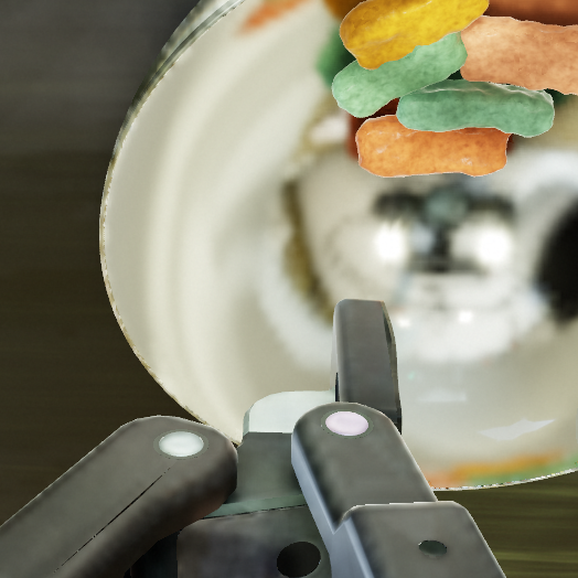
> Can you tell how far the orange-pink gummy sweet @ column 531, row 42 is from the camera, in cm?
21.7
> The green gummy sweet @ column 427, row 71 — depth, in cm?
22.4
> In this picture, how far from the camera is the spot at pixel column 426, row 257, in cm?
25.1
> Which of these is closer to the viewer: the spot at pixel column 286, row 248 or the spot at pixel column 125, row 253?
spot at pixel column 125, row 253
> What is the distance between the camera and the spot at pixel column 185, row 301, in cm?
22.4
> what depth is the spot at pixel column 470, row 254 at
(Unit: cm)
25.0
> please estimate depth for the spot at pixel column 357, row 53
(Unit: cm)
21.9
